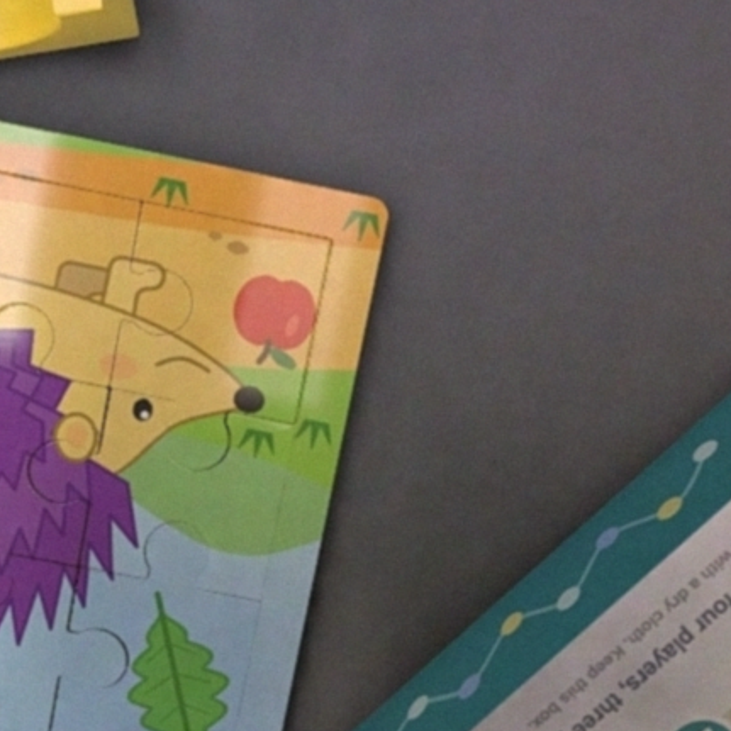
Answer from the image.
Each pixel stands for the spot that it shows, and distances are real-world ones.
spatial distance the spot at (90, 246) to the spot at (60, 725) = 10.8cm
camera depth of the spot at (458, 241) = 19.3cm
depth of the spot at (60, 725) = 20.6cm
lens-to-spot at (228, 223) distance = 18.5cm
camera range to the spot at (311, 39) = 18.4cm
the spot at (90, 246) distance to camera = 18.6cm
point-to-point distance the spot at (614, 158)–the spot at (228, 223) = 8.4cm
